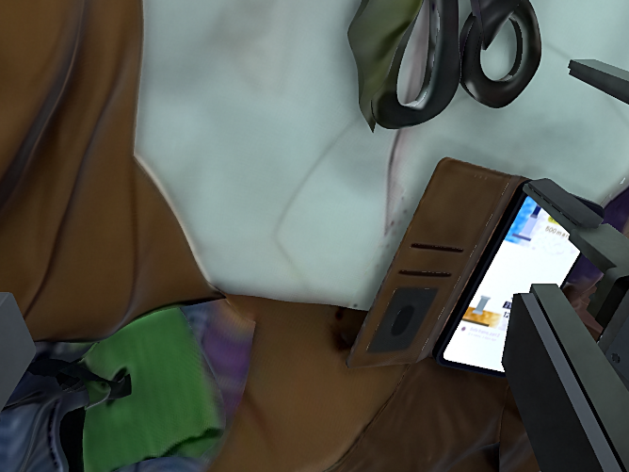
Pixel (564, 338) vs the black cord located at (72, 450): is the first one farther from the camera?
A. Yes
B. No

B. No

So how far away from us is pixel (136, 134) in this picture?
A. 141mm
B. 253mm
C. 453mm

B. 253mm

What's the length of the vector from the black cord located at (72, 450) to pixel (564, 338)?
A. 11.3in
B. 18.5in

A. 11.3in

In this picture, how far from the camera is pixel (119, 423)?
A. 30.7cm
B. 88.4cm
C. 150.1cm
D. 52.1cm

A. 30.7cm

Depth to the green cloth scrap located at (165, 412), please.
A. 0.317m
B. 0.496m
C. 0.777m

A. 0.317m

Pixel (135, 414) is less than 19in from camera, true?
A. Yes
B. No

A. Yes

